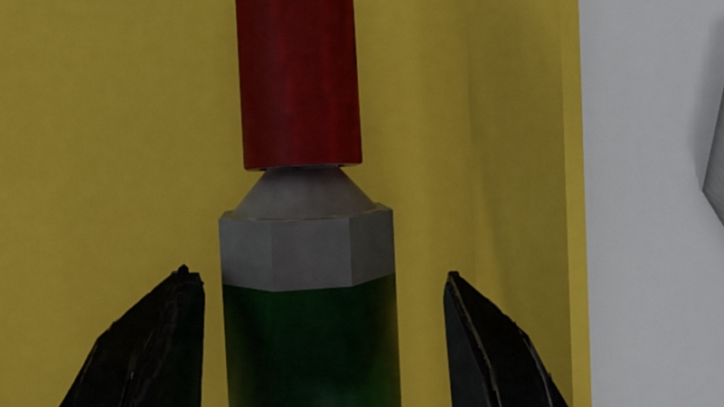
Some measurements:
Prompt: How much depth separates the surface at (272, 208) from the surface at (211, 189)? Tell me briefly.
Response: 26 mm, approximately.

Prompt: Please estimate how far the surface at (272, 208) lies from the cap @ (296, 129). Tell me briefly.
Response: It's about 15 mm.

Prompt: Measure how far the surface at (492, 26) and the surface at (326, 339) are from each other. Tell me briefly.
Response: ~68 mm

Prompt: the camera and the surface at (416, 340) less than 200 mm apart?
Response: Yes.

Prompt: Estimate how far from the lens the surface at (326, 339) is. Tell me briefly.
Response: Around 110 mm.

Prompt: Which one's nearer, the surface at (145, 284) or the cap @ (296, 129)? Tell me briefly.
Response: The cap @ (296, 129) is closer.

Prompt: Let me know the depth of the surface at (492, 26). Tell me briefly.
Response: Depth: 126 mm.

